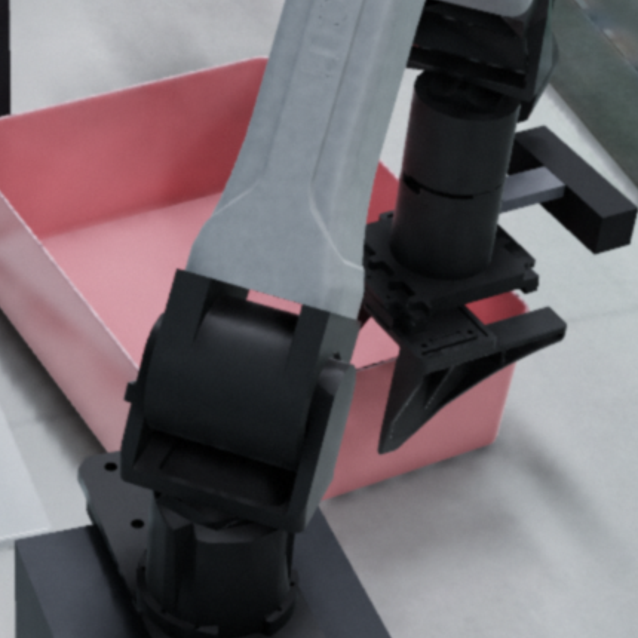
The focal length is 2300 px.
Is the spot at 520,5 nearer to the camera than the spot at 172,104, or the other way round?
The spot at 520,5.
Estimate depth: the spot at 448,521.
Around 4.5 ft.
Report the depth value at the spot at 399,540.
Around 4.4 ft.
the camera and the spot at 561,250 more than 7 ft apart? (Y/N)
N.
